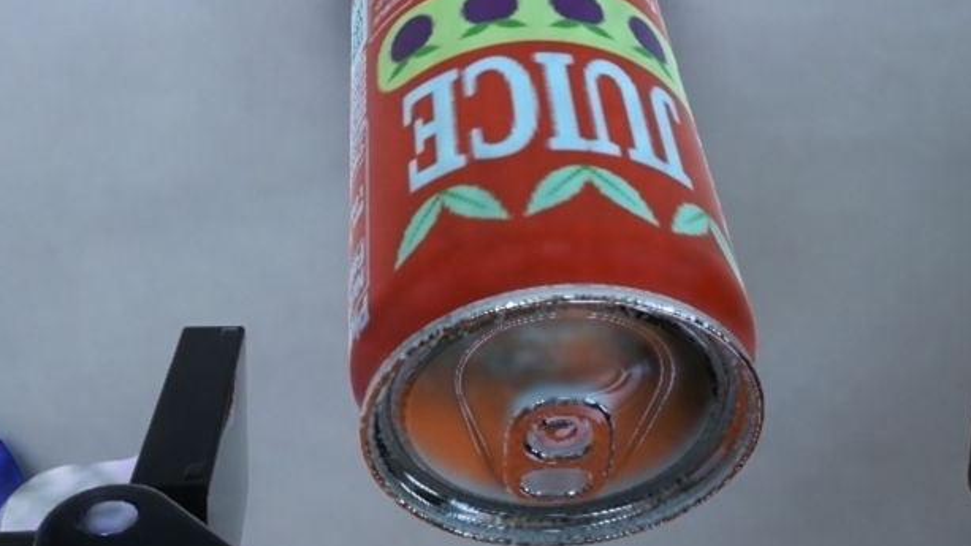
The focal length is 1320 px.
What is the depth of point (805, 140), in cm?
28.2
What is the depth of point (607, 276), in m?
0.16
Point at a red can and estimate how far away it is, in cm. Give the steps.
Pixel: (559, 374)
Edge pixels: (350, 234), (714, 189)
Size in the image = √((714 − 350)² + (234 − 189)²) = 367 px
Actual size ≈ 5.2 cm
Distance from the camera = focal length × actual size / size in the image = 1320 × 5.2 / 367 = 18.7 cm
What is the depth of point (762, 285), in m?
0.31
